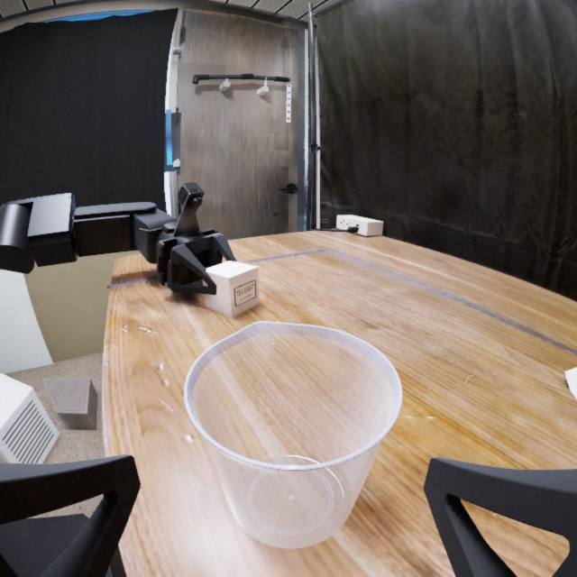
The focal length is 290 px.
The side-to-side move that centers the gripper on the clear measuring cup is 0.003 m left.
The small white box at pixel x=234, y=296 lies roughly 0.270 m from the fingertips.
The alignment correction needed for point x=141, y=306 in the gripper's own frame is 0.204 m left and 0.038 m up.
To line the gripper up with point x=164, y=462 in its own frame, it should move 0.077 m left and 0.050 m down.
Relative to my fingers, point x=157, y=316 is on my left.
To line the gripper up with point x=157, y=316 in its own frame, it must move 0.026 m up.
